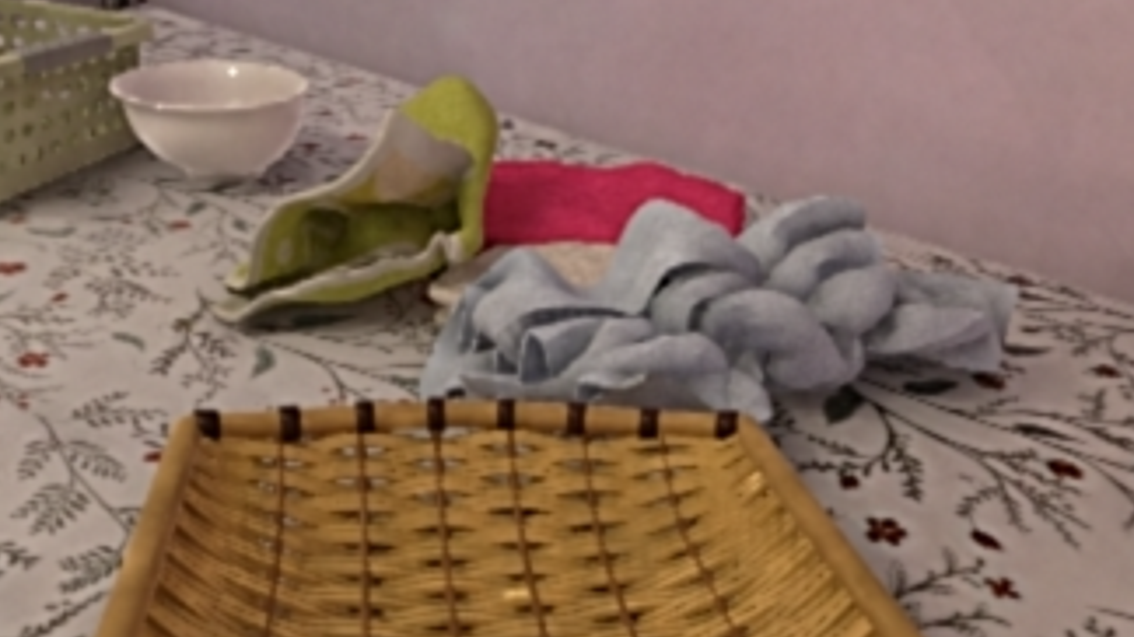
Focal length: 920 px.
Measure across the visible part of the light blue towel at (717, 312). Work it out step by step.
Physical span ≈ 26.7 cm
Opposite edges: (448, 318), (1014, 306)
Span in pixels = √((1014 − 448)² + (318 − 306)²) = 566 px
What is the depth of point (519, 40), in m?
0.772
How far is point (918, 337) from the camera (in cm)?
40.8
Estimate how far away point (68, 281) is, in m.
0.471
